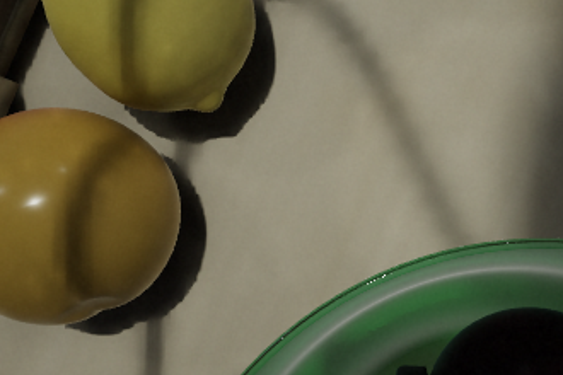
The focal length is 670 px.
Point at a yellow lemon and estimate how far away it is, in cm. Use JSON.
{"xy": [115, 2], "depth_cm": 16.1}
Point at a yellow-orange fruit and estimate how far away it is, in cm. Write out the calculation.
Pixel: (57, 213)
Edges: (57, 107), (57, 325)
Apparent span = 325 − 107 = 218 px
Real span ≈ 5.6 cm
Distance from the camera = focal length × real span ÷ apparent span = 670 × 5.6 ÷ 218 = 17.2 cm
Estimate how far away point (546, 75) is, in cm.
21.1
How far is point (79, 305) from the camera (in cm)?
17.4
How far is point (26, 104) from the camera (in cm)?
21.2
